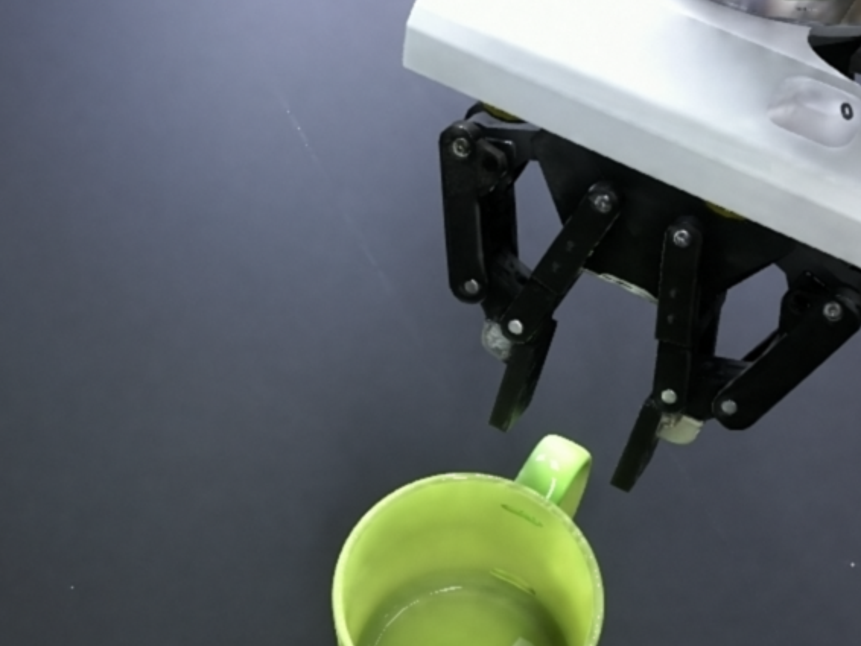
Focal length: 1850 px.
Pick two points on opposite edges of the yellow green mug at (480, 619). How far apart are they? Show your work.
Physical size ≈ 8.4 cm
Edges: (336, 632), (603, 608)
Size in pixels = √((603 − 336)² + (632 − 608)²) = 268 px
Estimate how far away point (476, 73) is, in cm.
46.0
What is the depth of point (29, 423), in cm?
73.7
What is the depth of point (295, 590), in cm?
69.6
